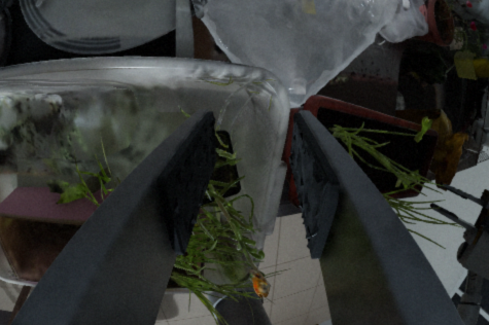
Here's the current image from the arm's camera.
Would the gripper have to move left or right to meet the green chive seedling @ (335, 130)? right
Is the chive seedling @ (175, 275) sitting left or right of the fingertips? Left, judging by the image.
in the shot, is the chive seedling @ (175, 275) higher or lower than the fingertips In the shot, the chive seedling @ (175, 275) appears lower than the fingertips.
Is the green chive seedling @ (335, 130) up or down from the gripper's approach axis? It's down.
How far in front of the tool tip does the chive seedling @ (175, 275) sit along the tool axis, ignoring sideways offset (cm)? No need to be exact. Still 6 cm.
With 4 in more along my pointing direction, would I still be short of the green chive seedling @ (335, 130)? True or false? True
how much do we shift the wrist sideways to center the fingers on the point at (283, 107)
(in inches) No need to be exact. 1 in to the right or so.
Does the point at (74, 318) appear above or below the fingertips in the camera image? In the camera image, the point at (74, 318) is below the fingertips.
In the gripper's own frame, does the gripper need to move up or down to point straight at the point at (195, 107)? It's down.
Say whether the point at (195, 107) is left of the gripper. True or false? True
